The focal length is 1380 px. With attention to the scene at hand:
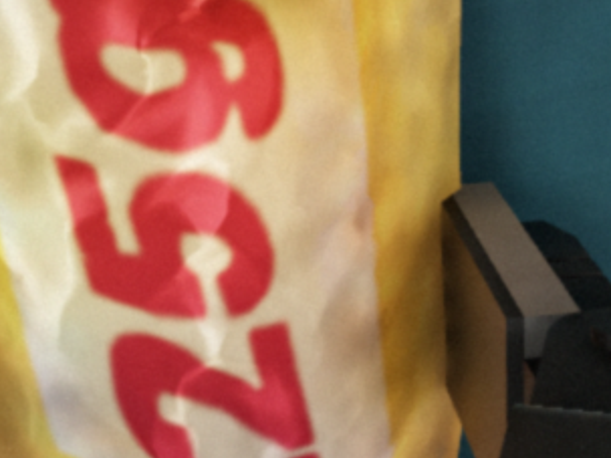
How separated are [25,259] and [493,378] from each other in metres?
0.045

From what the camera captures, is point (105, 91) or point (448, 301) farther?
point (448, 301)

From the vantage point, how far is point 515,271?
13.2 cm

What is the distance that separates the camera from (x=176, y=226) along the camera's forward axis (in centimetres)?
12.2

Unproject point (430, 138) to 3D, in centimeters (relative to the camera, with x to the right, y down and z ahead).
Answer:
(1.3, -0.9, 14.4)

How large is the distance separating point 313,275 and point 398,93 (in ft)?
0.067

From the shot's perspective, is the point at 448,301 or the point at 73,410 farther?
the point at 448,301

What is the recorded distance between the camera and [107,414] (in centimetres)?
12.9

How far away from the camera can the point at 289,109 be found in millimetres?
123

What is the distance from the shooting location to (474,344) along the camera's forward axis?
0.452ft

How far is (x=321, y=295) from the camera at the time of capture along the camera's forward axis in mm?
132

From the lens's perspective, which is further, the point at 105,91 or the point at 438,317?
the point at 438,317

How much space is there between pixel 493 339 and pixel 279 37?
34 millimetres

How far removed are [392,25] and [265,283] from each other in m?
0.028

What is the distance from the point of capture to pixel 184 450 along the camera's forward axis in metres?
0.131

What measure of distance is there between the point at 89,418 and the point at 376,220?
0.034 m

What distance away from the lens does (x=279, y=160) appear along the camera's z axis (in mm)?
124

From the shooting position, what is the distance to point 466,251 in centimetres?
13.7

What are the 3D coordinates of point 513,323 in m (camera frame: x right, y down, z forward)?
(0.018, 0.008, 0.123)

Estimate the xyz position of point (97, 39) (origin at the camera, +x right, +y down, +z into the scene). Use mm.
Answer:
(-18, -16, 115)
